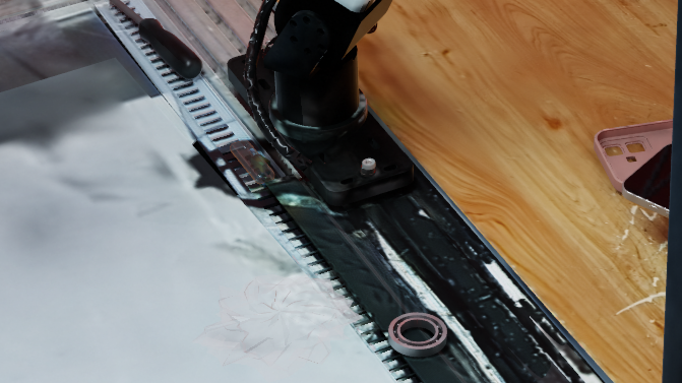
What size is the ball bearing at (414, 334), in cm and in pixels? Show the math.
Physical size ≈ 4.1 cm
Endpoints: (388, 334), (447, 334)
Size in pixels = 447 - 388 = 59 px
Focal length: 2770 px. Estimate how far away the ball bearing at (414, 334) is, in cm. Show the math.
Depth = focal length * physical size / size in pixels = 2770 * 4.1 / 59 = 192.5 cm
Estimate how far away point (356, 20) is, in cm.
201.3
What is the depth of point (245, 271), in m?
2.010
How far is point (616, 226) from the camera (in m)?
2.044
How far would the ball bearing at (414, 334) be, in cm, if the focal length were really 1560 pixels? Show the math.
Depth = focal length * physical size / size in pixels = 1560 * 4.1 / 59 = 108.4 cm
